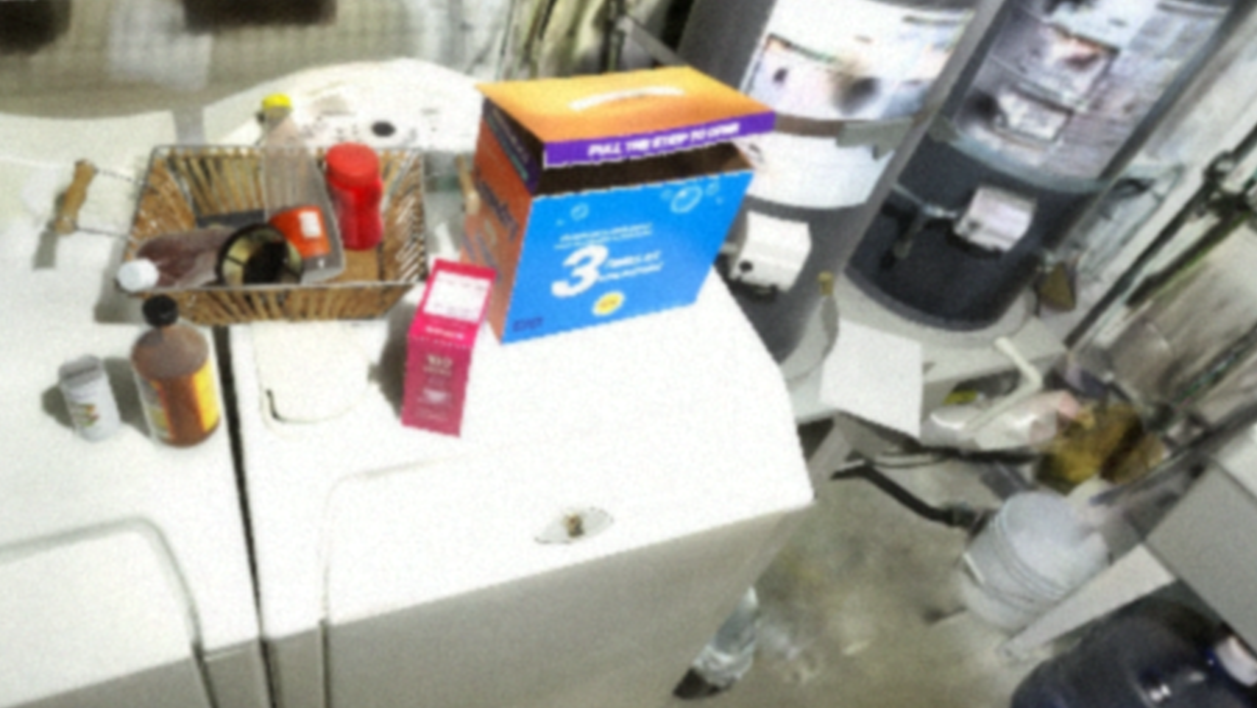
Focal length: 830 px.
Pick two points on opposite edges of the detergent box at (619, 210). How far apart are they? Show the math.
True span ≈ 30.6 cm
Endpoints: (608, 75), (628, 317)
Span in the image = √((628 − 608)² + (317 − 75)²) = 243 px
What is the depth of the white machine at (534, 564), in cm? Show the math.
True span ≈ 56.2 cm
Endpoints: (326, 629), (785, 488)
Span in the image = √((785 − 326)² + (629 − 488)²) = 480 px
Depth = focal length × true span / span in the image = 830 × 56.2 / 480 = 97.2 cm
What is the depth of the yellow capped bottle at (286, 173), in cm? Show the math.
True span ≈ 23.5 cm
Endpoints: (264, 103), (320, 281)
Span in the image = √((320 − 264)² + (281 − 103)²) = 187 px
Depth = focal length × true span / span in the image = 830 × 23.5 / 187 = 104.3 cm
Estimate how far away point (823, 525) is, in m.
2.040
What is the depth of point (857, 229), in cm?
151.9
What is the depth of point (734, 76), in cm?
132.6
